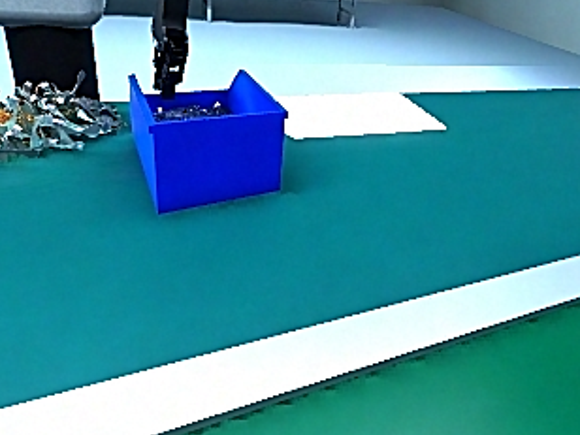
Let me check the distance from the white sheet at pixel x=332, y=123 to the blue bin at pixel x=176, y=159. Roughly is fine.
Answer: 29 cm.
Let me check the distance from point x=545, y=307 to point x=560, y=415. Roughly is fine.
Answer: 9 cm.
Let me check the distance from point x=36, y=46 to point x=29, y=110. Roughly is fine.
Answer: 31 cm.
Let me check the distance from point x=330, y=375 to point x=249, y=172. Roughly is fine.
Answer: 22 cm.
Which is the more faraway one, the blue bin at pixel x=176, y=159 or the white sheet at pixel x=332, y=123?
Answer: The white sheet.
